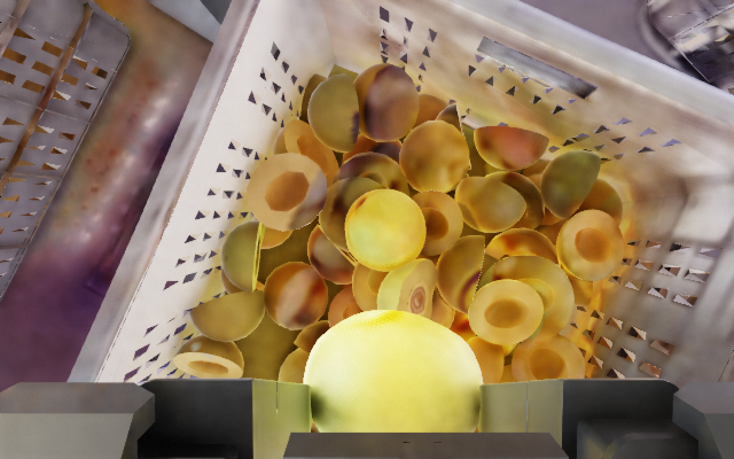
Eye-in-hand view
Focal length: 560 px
Operator: Quick one: depth of the surface at (410,454)?
Options: 18.3 centimeters | 35.3 centimeters | 9.5 centimeters
Robot: 9.5 centimeters
Operator: Between the surface at (474,298) and the surface at (410,454), what's the distance?
Options: 56.0 centimeters | 34.4 centimeters
Robot: 34.4 centimeters
Operator: What is the depth separation between the surface at (481,28) and the surface at (474,298), the farther of the two?
Options: 3.9 centimeters | 2.4 centimeters | 10.3 centimeters | 6.3 centimeters
Robot: 10.3 centimeters
Operator: distance camera the surface at (109,444)
Options: 22.5 centimeters | 10.3 centimeters
Robot: 10.3 centimeters
Operator: For this image, determine the depth of the surface at (618,290).
Options: 47.1 centimeters | 25.1 centimeters
Robot: 47.1 centimeters
